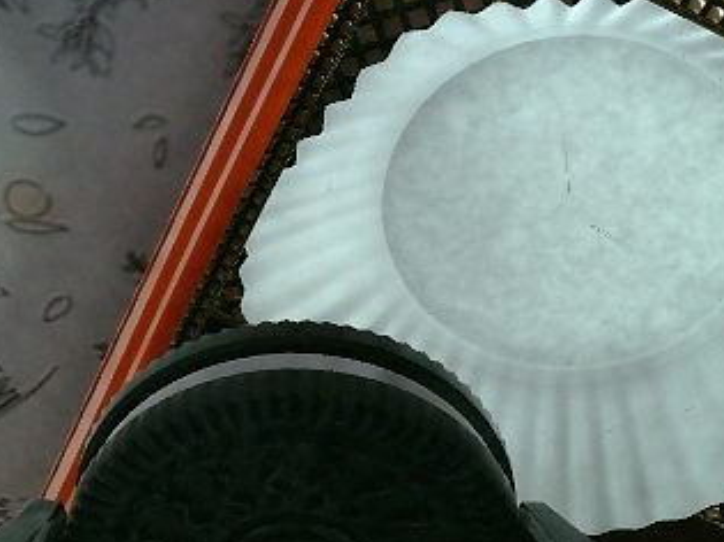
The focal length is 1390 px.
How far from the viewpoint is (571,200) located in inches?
8.49

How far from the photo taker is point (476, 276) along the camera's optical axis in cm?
22.5

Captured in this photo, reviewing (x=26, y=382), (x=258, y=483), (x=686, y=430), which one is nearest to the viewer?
(x=258, y=483)

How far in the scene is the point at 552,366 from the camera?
0.765 feet

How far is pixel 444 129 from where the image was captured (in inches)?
8.30

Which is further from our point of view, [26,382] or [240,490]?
[26,382]

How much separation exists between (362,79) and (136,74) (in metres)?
0.044

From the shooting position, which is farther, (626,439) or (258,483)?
(626,439)

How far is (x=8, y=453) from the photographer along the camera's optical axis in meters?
0.257

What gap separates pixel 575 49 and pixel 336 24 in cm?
5.8

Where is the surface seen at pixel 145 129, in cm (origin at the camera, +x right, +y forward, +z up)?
(-3.4, 21.8, 2.2)

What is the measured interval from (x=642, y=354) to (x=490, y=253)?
3.2cm

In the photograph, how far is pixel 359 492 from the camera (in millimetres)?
133

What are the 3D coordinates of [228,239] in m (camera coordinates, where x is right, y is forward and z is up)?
(-0.016, 0.171, 0.004)

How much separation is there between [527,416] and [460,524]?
9.7 cm

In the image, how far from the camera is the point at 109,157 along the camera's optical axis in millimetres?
221

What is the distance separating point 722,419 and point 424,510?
106 mm

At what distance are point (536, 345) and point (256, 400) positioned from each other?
4.38 inches

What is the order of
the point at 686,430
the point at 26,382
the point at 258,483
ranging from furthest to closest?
the point at 26,382
the point at 686,430
the point at 258,483

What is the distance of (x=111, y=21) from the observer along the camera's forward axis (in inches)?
8.22

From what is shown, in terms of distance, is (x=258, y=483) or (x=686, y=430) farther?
(x=686, y=430)

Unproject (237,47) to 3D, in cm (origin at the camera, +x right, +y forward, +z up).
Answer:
(-1.9, 21.0, 3.4)

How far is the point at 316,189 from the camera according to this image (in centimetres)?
20.8
